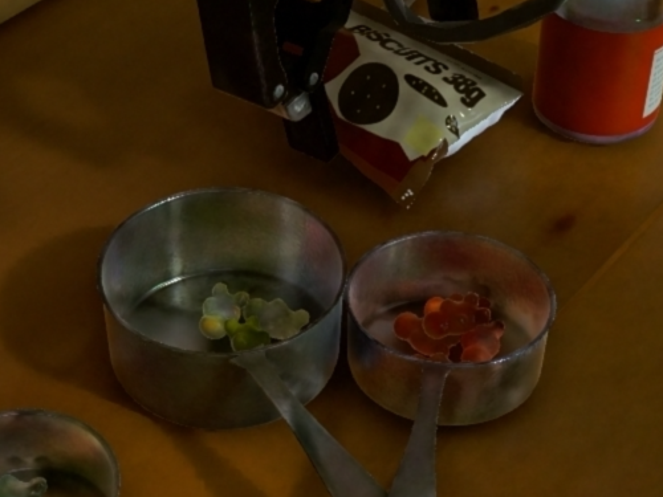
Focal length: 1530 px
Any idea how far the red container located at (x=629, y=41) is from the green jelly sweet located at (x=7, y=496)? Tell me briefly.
Around 11.8 inches.
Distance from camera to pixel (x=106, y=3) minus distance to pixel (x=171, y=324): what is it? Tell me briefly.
Just about 6.7 inches.
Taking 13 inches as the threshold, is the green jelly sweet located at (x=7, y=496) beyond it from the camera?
Yep.
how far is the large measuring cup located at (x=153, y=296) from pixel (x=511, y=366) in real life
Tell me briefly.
My estimate is 5.5 inches.
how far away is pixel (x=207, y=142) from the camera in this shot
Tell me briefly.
Roughly 25.2 inches from the viewpoint.
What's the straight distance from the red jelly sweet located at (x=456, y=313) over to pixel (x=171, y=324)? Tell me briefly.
Just about 4.1 inches.
